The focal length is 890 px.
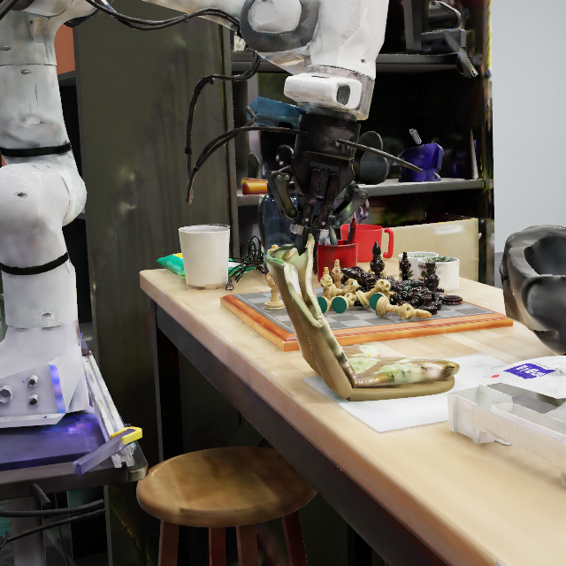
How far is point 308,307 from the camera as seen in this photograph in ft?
3.377

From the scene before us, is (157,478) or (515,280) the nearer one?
(515,280)

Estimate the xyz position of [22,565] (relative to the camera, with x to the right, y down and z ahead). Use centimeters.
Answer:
(-40.4, 43.9, 138.8)

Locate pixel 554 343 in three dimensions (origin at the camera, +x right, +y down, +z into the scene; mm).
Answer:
(335, 75, 1101)

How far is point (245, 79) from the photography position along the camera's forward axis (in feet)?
3.880

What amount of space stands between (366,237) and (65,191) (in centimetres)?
87.7

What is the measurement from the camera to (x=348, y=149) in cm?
106.6

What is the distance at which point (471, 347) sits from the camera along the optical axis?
4.216ft

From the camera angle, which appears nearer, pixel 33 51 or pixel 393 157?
pixel 393 157

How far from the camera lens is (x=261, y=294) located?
1.624 m

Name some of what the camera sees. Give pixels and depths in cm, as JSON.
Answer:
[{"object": "white cup", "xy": [197, 256], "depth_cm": 177.6}, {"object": "stool", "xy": [217, 505], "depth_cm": 148.5}]

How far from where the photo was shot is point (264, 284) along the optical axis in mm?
1842

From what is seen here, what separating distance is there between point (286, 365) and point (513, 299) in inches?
12.41

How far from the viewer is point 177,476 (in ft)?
5.334

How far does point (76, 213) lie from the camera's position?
1.425 metres

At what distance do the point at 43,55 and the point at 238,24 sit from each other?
30.8 cm

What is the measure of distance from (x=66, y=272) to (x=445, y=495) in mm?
778

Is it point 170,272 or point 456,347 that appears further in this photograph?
point 170,272
